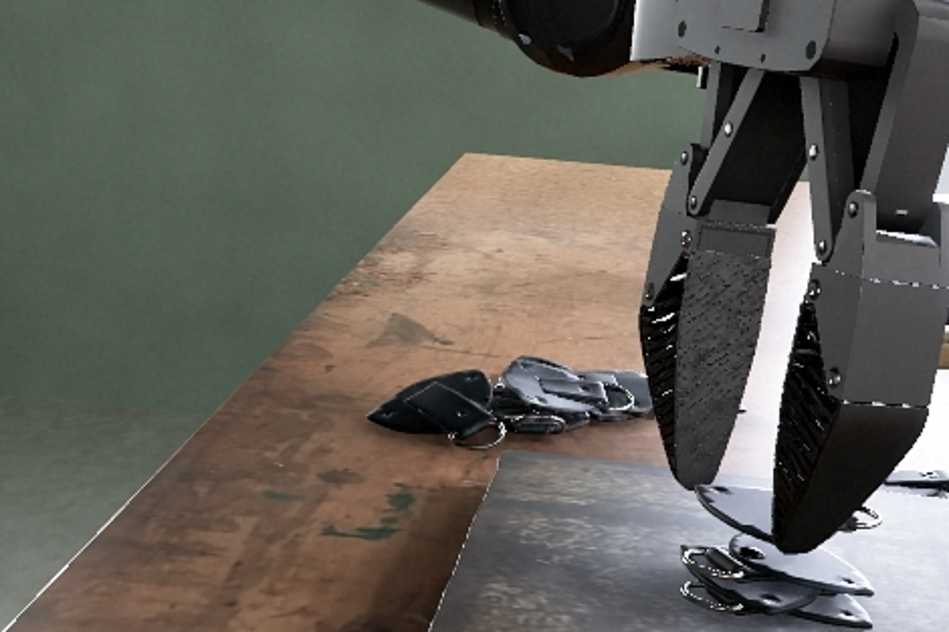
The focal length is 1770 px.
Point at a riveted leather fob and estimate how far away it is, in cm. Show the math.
Location: (820, 566)
Edges: (684, 552), (858, 571)
Span in pixels = √((858 - 684)² + (571 - 552)²) = 175 px
Real span ≈ 5.0 cm
Depth = focal length × real span / span in pixels = 1770 × 5.0 / 175 = 50.6 cm
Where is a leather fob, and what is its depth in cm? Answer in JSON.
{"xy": [461, 412], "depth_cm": 69.9}
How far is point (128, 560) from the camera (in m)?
0.540
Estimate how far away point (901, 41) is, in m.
0.422
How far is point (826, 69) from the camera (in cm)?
42.6
